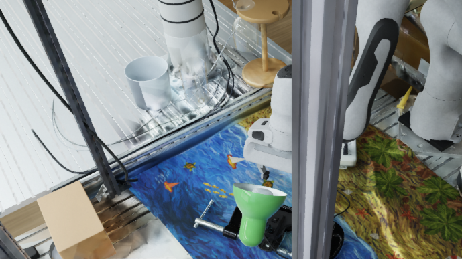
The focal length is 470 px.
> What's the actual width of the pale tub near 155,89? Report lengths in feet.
0.4 ft
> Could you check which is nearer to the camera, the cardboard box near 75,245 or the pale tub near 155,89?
the cardboard box
